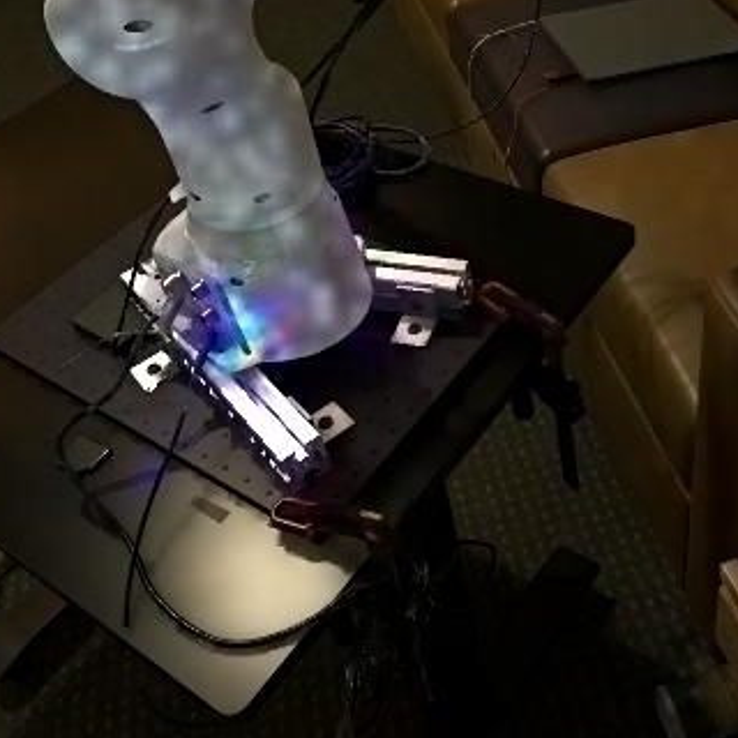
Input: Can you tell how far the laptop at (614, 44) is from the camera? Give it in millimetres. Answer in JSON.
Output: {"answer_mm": 1749}
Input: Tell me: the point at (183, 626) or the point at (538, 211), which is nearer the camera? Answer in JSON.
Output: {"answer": "point at (183, 626)"}
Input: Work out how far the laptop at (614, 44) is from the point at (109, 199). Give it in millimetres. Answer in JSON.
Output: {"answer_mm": 995}
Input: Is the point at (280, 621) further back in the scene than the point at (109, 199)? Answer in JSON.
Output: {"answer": false}
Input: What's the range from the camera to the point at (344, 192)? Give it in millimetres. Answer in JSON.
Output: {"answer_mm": 1144}
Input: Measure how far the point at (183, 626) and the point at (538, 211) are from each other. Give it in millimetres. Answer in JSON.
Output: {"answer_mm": 544}
